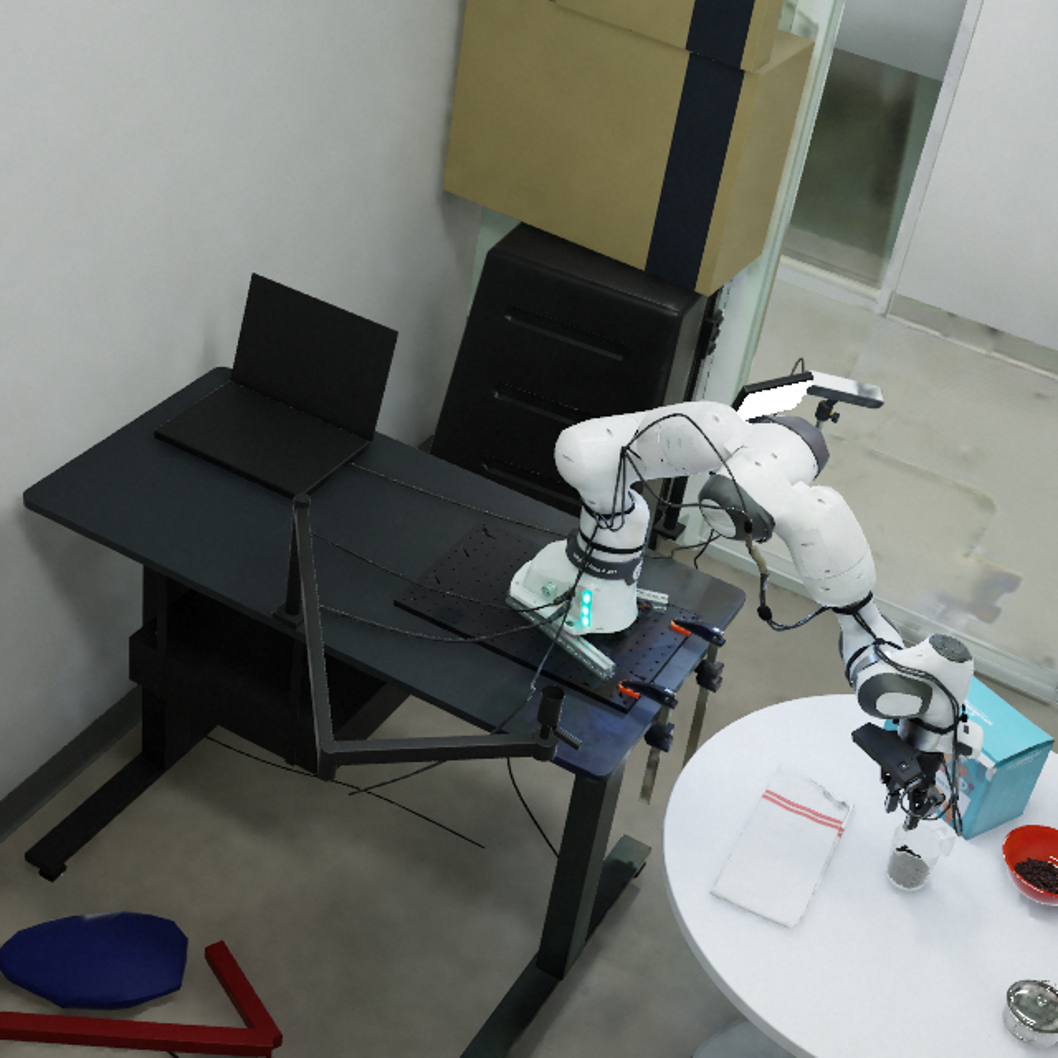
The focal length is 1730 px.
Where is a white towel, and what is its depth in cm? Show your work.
Location: (786, 827)
Edges: (744, 826), (826, 871)
Span in the image = sqrt((826 - 744)^2 + (871 - 826)^2) = 94 px
Actual span ≈ 15.0 cm
Distance = focal length * actual span / span in the image = 1730 * 15.0 / 94 = 276.1 cm
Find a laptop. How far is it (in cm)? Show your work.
Location: (303, 432)
Edges: (244, 477), (324, 301)
Span in the image = sqrt((324 - 244)^2 + (477 - 301)^2) = 193 px
Actual span ≈ 38.8 cm
Distance = focal length * actual span / span in the image = 1730 * 38.8 / 193 = 347.8 cm
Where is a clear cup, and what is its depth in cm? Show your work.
Location: (931, 845)
Edges: (910, 890), (927, 825)
Span in the image = sqrt((927 - 910)^2 + (890 - 825)^2) = 67 px
Actual span ≈ 10.9 cm
Distance = focal length * actual span / span in the image = 1730 * 10.9 / 67 = 281.4 cm
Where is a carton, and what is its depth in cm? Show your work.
Location: (635, 118)
Edges: (451, 125), (783, 167)
Span in the image = sqrt((783 - 451)^2 + (167 - 125)^2) = 335 px
Actual span ≈ 78.9 cm
Distance = focal length * actual span / span in the image = 1730 * 78.9 / 335 = 407.5 cm
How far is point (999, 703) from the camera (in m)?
2.982
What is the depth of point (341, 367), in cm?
336.1
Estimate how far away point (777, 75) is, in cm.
374.7
